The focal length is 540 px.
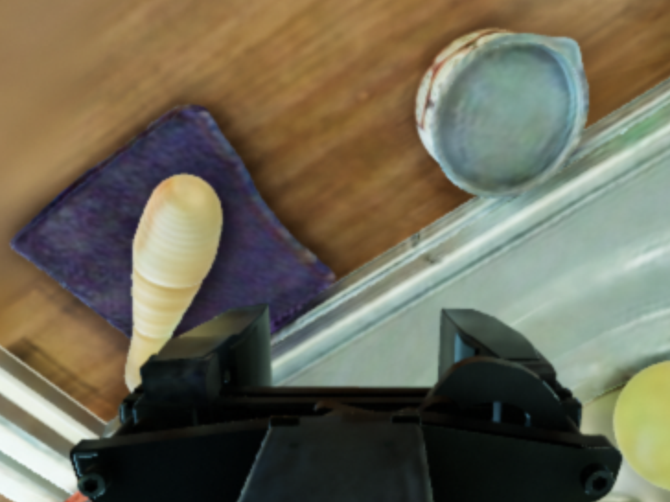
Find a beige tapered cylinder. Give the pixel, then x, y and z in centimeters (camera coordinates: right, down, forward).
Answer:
(168, 243), at (-6.4, -0.2, 21.4)

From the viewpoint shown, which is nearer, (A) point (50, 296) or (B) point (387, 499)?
(B) point (387, 499)

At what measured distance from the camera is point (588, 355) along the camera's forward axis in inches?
7.91

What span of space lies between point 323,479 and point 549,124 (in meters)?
0.20

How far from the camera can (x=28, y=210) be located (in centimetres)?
25.1

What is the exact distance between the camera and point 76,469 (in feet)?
0.33

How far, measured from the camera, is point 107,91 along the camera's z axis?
0.23 m

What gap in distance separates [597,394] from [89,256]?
8.75 inches

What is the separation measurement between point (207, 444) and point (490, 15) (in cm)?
21.0

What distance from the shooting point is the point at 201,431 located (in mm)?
100

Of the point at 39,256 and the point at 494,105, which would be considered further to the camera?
the point at 39,256

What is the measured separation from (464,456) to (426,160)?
183mm

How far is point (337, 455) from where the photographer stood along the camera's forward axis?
0.09 meters

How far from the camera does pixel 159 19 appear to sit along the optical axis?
22.2 cm

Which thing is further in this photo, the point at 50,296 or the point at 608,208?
the point at 50,296

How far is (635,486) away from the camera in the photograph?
0.23m

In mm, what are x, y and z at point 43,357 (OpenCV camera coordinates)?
(-149, 55, 286)

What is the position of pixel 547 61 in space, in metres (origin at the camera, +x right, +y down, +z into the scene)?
(0.086, -0.076, 0.218)
